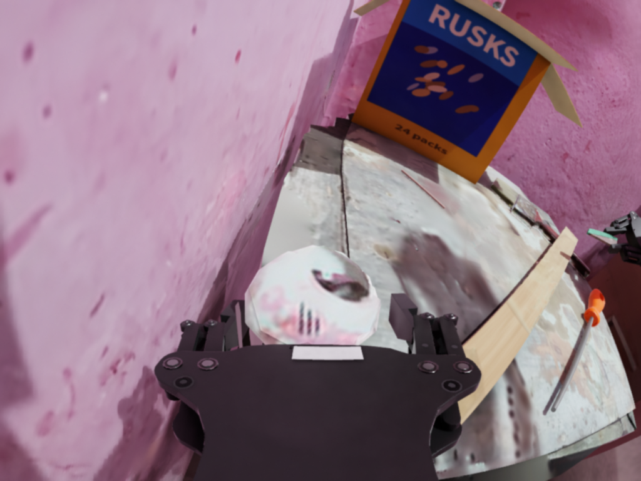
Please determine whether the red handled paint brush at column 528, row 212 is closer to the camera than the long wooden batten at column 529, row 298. nope
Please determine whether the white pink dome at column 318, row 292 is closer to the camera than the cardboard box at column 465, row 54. yep
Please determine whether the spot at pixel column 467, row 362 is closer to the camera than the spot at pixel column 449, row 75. yep
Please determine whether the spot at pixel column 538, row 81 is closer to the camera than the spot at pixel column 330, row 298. nope
